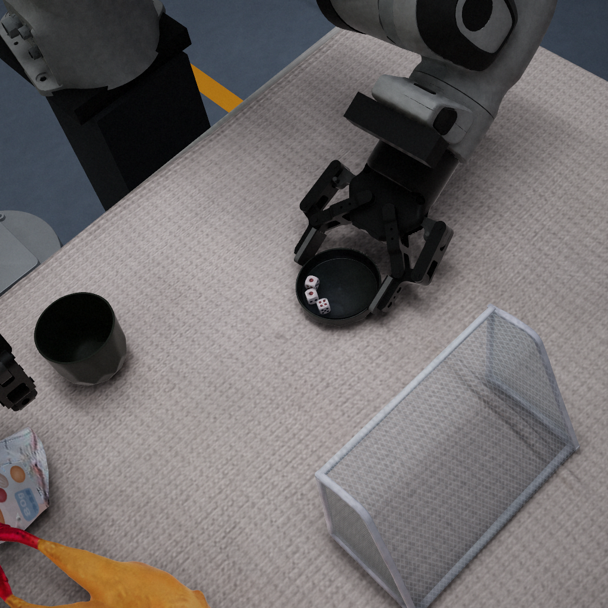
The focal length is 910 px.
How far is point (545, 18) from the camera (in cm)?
81.3
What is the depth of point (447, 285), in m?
0.87
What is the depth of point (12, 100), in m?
2.16
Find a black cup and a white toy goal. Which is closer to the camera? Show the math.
Black cup: pixel (76, 325), depth ~ 87.8 cm
White toy goal: pixel (387, 500), depth ~ 65.3 cm
Compare the depths: 65.3 < 87.8
Answer: white toy goal
